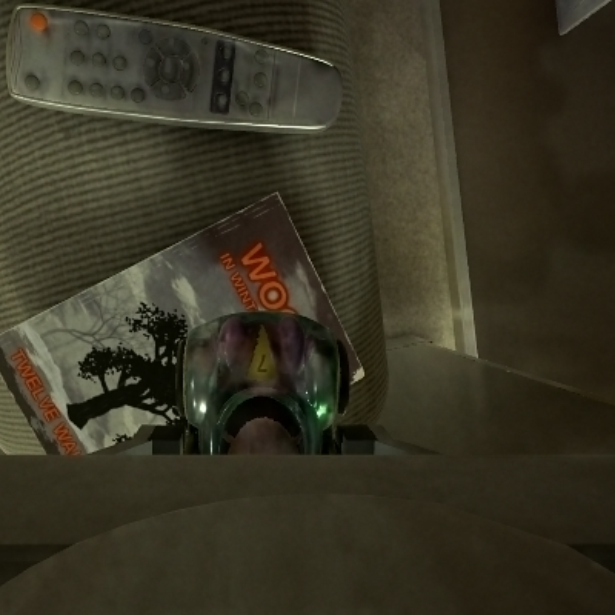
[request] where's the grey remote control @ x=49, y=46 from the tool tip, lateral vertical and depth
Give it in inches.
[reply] Left: 4.0in, up: 6.5in and forward: 3.5in
